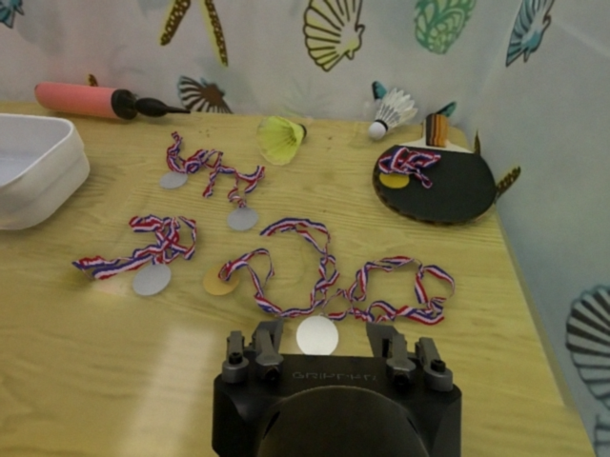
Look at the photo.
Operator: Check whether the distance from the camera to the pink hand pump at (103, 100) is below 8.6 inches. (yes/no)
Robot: no
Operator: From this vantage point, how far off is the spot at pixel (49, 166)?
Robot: approx. 13.5 inches
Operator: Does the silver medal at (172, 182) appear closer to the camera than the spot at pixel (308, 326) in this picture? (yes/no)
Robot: no
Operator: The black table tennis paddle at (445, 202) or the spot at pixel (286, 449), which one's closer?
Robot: the spot at pixel (286, 449)
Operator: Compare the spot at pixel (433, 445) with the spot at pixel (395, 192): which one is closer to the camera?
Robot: the spot at pixel (433, 445)
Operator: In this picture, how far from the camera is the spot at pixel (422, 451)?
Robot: approx. 2.7 inches
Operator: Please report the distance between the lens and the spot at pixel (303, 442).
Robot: approx. 2.5 inches
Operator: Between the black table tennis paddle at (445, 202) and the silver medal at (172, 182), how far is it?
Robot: approx. 14.6 inches
